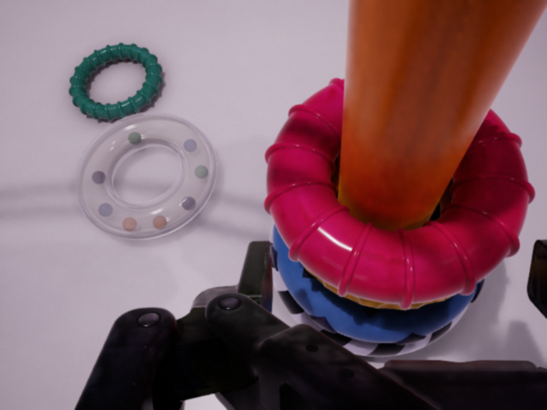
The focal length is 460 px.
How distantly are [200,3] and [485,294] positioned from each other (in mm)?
282

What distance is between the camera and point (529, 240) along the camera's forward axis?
249 millimetres

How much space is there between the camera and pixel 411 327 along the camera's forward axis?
0.187m

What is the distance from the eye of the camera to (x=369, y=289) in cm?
14.9

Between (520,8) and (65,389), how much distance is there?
249mm

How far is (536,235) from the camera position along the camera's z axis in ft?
0.820

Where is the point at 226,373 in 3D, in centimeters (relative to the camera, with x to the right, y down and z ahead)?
(-1.1, 4.1, 11.2)

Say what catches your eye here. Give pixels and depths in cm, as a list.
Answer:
- ribbed ring (357,253): 14.7 cm
- clear ring (201,177): 25.9 cm
- green ring (137,52): 31.8 cm

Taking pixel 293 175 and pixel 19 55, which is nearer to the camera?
pixel 293 175

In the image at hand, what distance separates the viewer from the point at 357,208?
16.4 centimetres

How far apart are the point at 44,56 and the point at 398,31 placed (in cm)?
32.5

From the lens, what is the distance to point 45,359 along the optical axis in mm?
242

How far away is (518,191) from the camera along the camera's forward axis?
0.504 ft

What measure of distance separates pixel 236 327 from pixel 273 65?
0.248 metres

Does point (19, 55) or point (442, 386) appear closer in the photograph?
point (442, 386)

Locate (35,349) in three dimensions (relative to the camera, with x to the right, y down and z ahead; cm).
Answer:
(-12.5, 7.6, 24.5)

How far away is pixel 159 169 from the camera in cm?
28.9

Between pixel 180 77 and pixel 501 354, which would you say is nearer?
pixel 501 354
